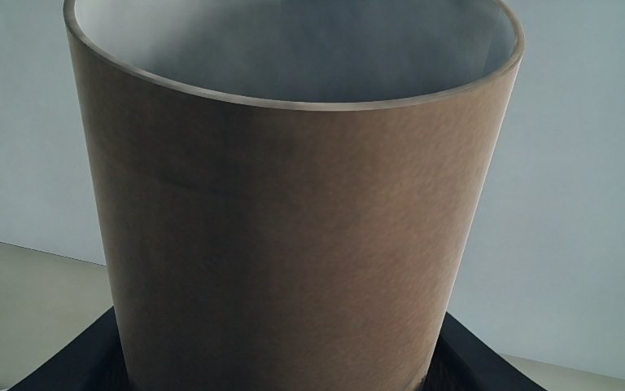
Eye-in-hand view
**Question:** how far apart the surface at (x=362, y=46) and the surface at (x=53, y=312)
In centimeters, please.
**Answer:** around 66.8 centimeters

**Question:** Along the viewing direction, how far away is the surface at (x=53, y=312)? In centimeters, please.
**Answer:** around 67.1 centimeters

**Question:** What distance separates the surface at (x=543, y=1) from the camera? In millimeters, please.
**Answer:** around 450 millimeters

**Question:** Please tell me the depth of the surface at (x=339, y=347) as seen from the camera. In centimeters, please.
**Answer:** around 6.8 centimeters

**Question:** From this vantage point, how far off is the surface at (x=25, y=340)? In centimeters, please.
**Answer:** around 63.8 centimeters

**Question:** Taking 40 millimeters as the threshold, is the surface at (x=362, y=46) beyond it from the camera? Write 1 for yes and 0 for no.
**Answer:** 1

